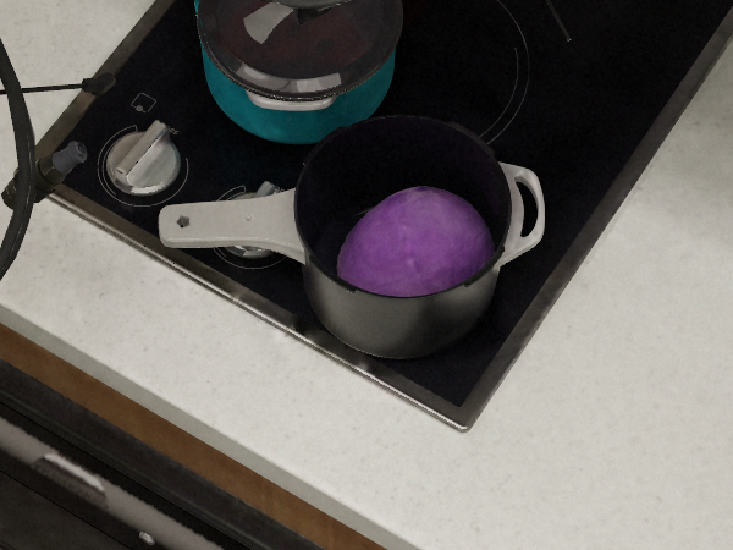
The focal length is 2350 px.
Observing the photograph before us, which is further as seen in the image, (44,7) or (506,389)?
(44,7)

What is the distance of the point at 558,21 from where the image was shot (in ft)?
3.436

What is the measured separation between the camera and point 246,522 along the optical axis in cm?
139.0

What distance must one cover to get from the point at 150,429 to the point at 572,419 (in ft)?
0.877

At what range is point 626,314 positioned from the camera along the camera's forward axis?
130.2 cm

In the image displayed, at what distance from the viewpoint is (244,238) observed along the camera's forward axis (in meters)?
1.233

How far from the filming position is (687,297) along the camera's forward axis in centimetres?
130.7

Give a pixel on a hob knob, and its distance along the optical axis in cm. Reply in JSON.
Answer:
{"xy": [145, 166], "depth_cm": 132.9}

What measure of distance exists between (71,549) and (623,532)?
484mm

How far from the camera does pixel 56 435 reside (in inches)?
55.78

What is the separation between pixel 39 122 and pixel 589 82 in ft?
1.048

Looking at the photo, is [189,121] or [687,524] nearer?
[687,524]

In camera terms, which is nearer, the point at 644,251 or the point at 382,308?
the point at 382,308

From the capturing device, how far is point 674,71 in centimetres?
137.4

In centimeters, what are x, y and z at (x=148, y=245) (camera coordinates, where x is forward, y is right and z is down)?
(131.7, -12.2, -1.7)

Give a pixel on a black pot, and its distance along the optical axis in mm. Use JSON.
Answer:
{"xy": [352, 157], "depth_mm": 1282}

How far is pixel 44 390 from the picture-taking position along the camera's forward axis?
1.432 metres

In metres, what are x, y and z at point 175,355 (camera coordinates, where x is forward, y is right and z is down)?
(1.289, -0.105, 0.044)

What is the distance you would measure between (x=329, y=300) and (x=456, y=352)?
0.085 m
